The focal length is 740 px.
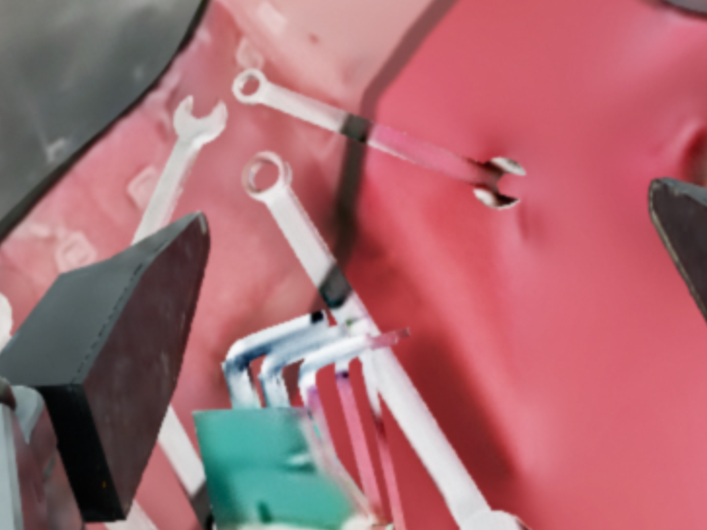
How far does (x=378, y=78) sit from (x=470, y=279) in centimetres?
8.6

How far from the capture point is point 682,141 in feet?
0.807

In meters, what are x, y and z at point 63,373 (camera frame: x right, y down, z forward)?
(-0.032, 0.012, 0.081)

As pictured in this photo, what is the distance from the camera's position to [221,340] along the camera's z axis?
0.887 ft

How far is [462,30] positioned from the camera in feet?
0.905

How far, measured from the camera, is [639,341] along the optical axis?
23.5 centimetres

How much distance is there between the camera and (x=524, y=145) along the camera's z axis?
25.9cm

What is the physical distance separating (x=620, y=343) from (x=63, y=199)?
0.723 ft

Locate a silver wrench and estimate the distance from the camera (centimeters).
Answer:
[388, 378], 24.8 centimeters

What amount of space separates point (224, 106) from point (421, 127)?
8.0 cm

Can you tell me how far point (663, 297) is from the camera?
236 millimetres

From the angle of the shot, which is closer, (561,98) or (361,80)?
(561,98)

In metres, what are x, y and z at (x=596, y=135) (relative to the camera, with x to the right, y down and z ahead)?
(0.083, -0.045, 0.254)

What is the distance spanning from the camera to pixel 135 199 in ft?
0.966

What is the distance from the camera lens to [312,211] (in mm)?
274

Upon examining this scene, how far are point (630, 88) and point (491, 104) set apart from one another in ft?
0.152
